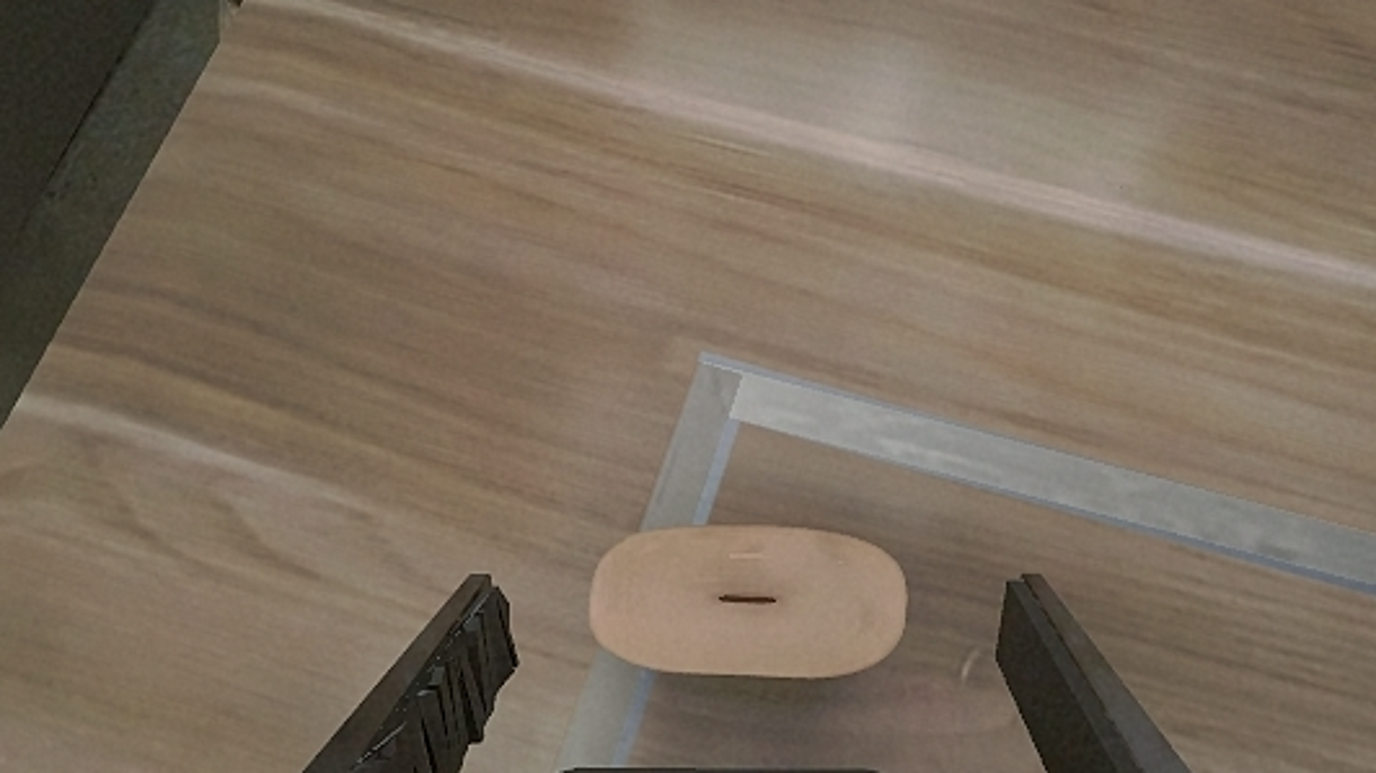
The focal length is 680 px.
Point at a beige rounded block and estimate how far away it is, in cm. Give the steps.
Location: (753, 575)
Edge pixels: (590, 601), (907, 601)
Size in pixels = 907 - 590 = 317 px
Actual size ~ 6.2 cm
Depth = focal length * actual size / size in pixels = 680 * 6.2 / 317 = 13.3 cm
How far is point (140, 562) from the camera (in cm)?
21.4
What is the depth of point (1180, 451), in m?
0.222
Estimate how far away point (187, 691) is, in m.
0.206
